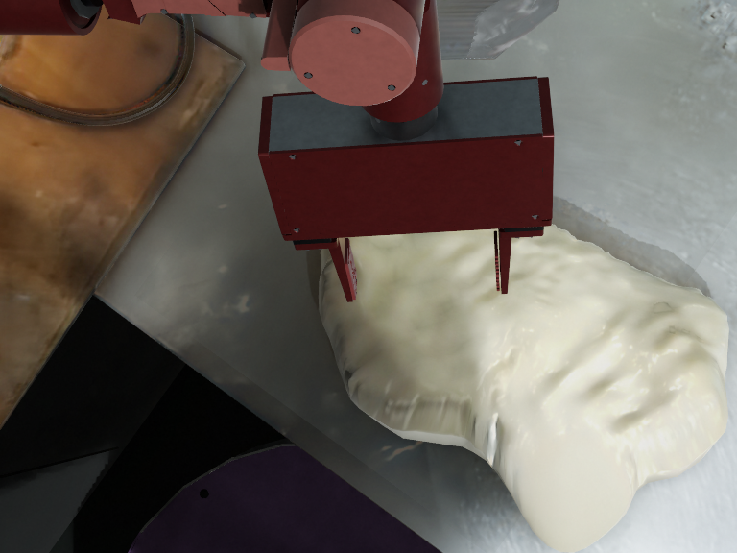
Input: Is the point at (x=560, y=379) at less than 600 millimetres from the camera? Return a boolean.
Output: False
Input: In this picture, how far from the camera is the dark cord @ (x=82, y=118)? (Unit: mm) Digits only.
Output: 1084
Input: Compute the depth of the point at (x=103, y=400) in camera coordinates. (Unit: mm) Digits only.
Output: 1524
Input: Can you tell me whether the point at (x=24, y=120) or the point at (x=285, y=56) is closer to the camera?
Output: point at (x=285, y=56)
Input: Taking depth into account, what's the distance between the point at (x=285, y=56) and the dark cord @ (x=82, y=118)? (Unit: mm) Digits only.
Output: 625
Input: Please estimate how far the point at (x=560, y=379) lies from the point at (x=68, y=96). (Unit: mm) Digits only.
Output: 510
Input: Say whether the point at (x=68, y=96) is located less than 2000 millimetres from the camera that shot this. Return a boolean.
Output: True
